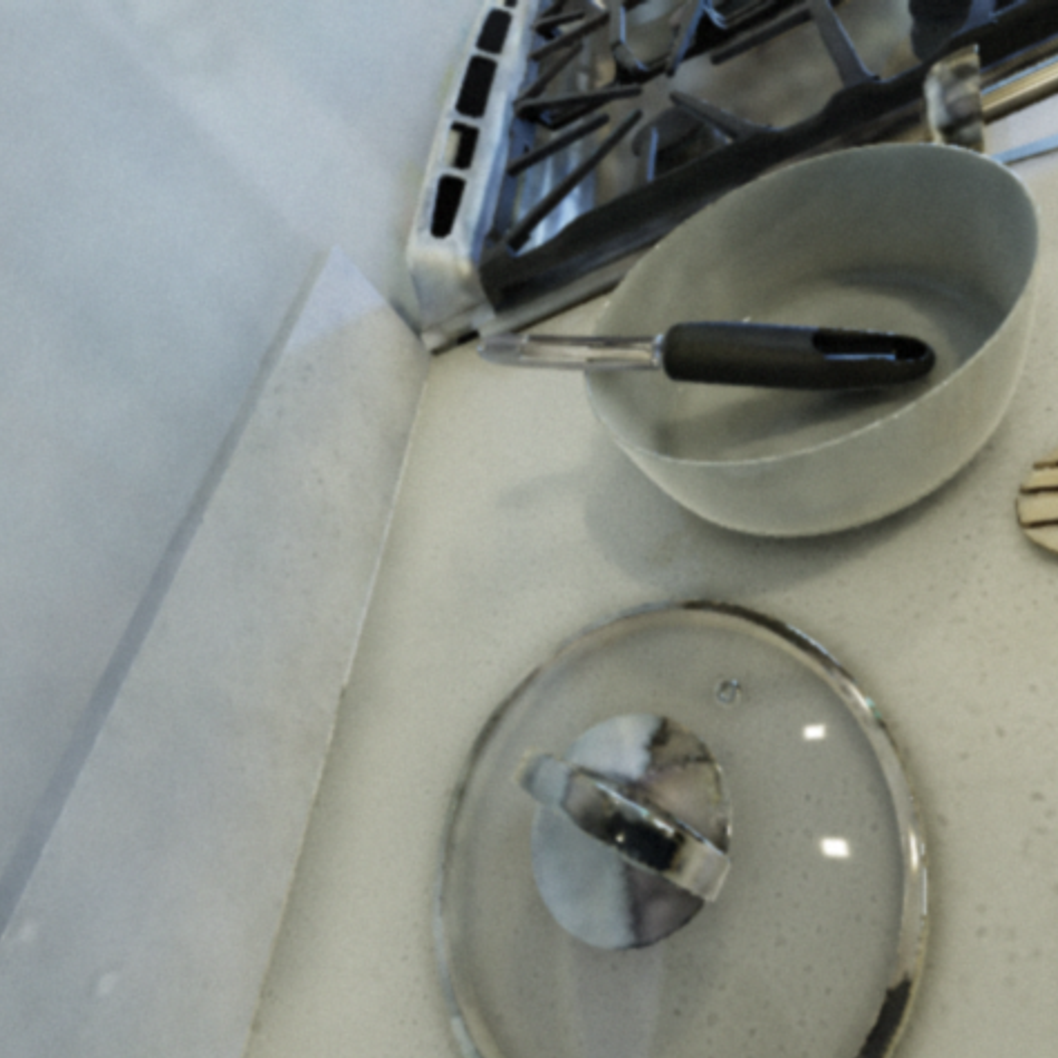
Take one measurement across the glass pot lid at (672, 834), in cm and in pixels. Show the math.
Physical span ~ 17.4 cm
Opposite edges: (439, 834), (924, 834)
Apparent span = 924 - 439 = 485 px
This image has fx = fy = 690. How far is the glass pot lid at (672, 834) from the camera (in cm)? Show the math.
Depth = focal length * physical span / apparent span = 690 * 17.4 / 485 = 24.8 cm
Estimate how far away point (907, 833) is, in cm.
19.9
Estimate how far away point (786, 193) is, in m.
0.324
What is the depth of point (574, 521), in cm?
35.1
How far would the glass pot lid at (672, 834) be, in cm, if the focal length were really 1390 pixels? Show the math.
Depth = focal length * physical span / apparent span = 1390 * 17.4 / 485 = 49.9 cm
